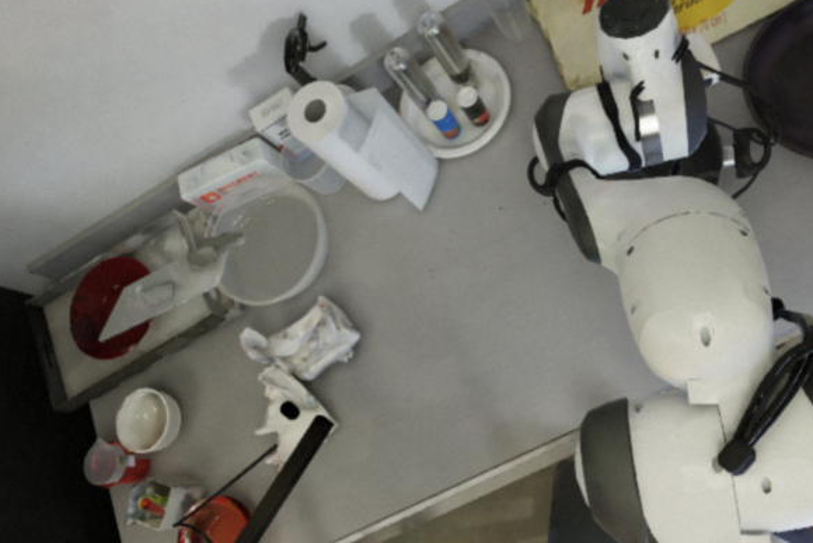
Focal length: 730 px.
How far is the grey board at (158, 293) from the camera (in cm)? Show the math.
Physical size ~ 34.8 cm
Opposite edges: (103, 328), (245, 240)
Apparent size = sqrt((245 - 103)**2 + (328 - 240)**2) = 167 px
Depth = focal length * physical size / apparent size = 730 * 34.8 / 167 = 152.1 cm
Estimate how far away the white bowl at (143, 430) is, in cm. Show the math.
Physical size ~ 13.5 cm
Opposite edges: (116, 420), (180, 420)
Apparent size = 180 - 116 = 64 px
Depth = focal length * physical size / apparent size = 730 * 13.5 / 64 = 154.0 cm
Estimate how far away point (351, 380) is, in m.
1.402
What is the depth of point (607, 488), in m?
0.520
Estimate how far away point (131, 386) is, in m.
1.567
